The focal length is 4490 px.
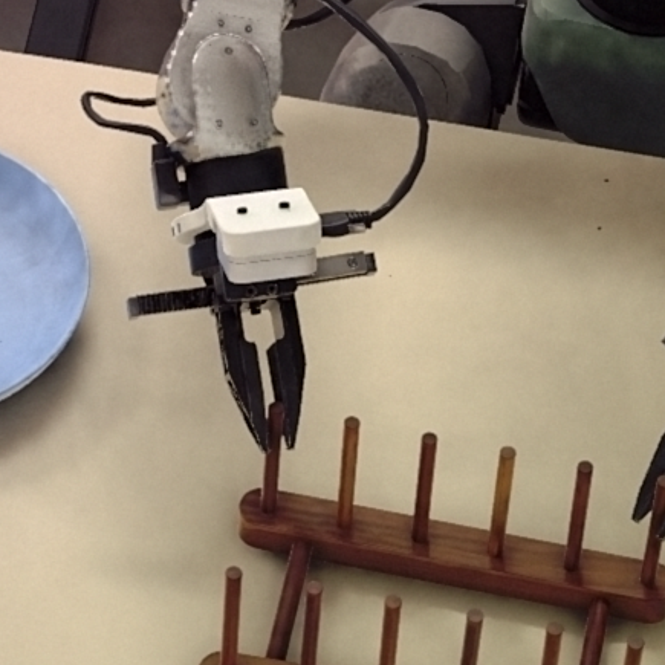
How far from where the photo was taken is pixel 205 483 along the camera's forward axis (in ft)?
7.313

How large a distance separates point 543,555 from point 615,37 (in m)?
0.431

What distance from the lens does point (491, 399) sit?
7.460 ft

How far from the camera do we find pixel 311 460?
7.356 ft

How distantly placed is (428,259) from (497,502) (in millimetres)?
220

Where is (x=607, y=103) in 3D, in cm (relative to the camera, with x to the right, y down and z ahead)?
(15.5, -13.0, 253.9)

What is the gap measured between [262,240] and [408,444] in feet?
0.710

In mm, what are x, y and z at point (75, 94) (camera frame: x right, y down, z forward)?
(-137, -127, 2396)

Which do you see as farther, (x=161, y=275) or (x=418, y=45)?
(x=418, y=45)

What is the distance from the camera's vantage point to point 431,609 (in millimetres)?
2186

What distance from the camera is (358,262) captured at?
2.148 meters

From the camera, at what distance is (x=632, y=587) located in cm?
217.6

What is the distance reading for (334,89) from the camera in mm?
2568

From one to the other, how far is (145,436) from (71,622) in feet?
0.401

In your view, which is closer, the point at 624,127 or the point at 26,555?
the point at 26,555

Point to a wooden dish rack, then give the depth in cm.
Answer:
[441,563], 218.2 cm

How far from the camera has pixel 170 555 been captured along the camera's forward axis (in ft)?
7.214

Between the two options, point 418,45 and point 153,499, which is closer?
point 153,499
